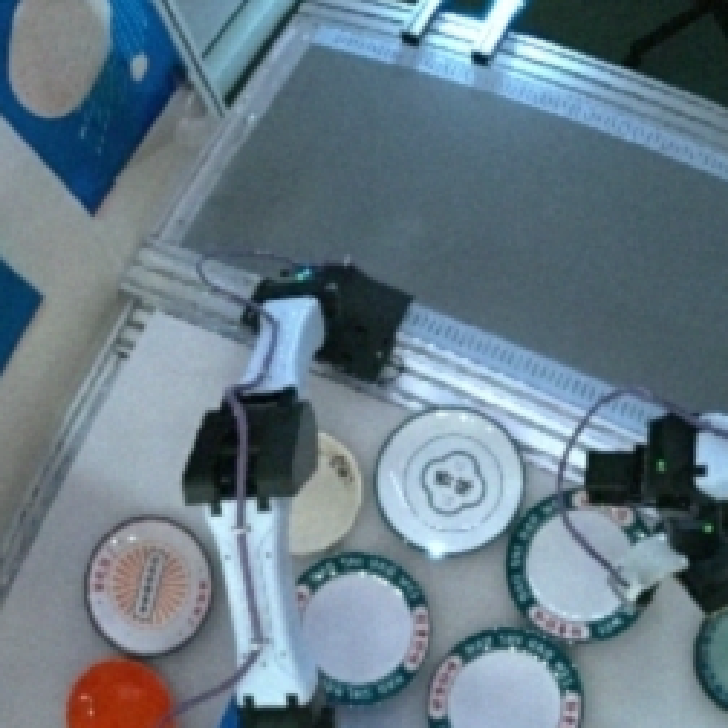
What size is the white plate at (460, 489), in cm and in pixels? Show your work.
Real span ≈ 17.9 cm
Edges: (381, 515), (516, 447)
Apparent span = √((516 − 381)² + (515 − 447)²) = 151 px
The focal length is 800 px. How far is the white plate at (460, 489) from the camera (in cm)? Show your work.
Distance from the camera = focal length × real span ÷ apparent span = 800 × 17.9 ÷ 151 = 94.8 cm
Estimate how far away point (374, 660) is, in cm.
92.0
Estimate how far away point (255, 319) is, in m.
1.024
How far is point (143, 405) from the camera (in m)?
1.051
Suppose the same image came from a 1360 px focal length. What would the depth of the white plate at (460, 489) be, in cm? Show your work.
Distance from the camera = focal length × real span ÷ apparent span = 1360 × 17.9 ÷ 151 = 161.2 cm
